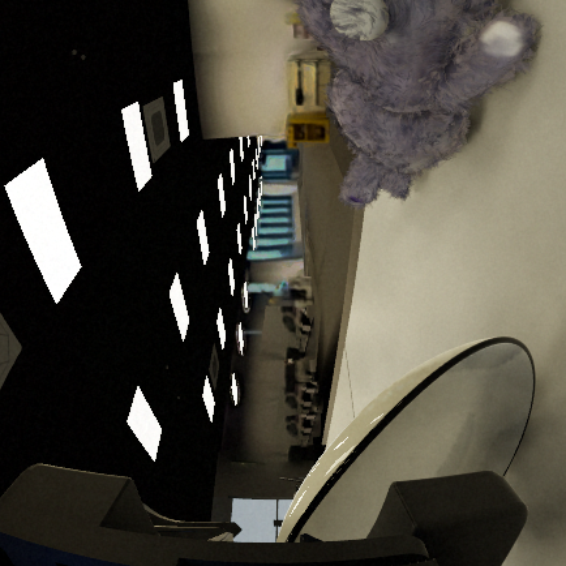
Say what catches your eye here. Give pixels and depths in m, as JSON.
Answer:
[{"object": "purple plush toy", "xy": [404, 128], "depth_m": 0.240}]

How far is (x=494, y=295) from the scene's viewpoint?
0.771 ft

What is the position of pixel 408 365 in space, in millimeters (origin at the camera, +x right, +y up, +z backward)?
(160, -102, -427)

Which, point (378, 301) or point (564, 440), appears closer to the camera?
point (564, 440)

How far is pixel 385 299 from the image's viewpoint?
551mm

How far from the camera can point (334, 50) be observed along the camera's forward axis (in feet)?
0.809

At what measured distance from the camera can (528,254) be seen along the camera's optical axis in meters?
0.193

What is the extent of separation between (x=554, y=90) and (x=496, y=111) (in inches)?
2.74

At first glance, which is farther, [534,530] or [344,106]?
[344,106]

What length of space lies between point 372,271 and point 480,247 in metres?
0.384

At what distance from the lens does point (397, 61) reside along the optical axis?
0.593ft

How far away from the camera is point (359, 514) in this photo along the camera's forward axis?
149mm

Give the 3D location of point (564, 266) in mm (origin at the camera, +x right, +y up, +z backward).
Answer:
(156, 15, -158)

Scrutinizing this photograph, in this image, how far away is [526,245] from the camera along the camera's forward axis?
0.641ft

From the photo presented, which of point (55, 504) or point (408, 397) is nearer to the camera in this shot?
point (55, 504)

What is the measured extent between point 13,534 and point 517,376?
210 millimetres

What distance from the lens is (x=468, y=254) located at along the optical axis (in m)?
0.278

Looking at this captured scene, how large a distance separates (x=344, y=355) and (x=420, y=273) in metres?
0.584
